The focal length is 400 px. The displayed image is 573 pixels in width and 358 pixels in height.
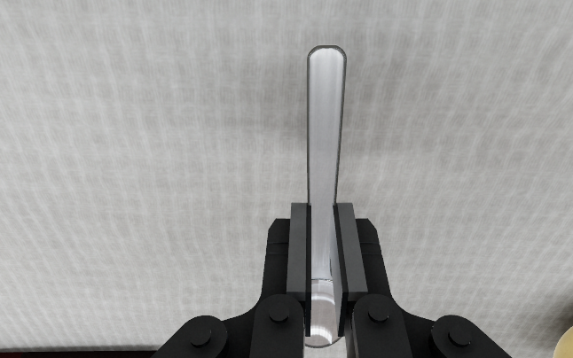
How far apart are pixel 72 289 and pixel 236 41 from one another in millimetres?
187

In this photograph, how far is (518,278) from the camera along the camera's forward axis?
0.710ft

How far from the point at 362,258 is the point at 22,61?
0.143 meters

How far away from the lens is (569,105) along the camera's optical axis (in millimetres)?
151

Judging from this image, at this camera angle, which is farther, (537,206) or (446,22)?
(537,206)

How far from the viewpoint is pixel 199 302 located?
0.245 meters

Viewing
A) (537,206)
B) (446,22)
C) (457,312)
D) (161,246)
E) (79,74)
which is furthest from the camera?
(457,312)

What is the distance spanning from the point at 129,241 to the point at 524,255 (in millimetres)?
208

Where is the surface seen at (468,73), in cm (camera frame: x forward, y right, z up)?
(14.5, 6.8, 3.9)

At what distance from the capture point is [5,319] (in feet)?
0.873

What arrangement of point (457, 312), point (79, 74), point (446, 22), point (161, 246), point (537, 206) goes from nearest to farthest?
point (446, 22) < point (79, 74) < point (537, 206) < point (161, 246) < point (457, 312)

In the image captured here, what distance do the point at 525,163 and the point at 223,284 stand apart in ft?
0.552

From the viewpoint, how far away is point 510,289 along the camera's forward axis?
8.76 inches

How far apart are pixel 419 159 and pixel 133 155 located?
12.5cm

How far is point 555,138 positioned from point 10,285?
298 mm

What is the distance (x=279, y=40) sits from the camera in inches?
5.58

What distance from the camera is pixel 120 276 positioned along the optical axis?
23.2 cm

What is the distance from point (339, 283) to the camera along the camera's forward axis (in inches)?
4.35

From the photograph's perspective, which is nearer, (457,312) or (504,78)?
(504,78)

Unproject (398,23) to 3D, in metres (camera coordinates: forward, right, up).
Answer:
(0.136, 0.039, 0.054)

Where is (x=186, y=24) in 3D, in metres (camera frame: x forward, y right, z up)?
(0.140, -0.035, 0.054)

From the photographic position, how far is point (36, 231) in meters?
0.212

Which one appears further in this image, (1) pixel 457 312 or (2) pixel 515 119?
(1) pixel 457 312
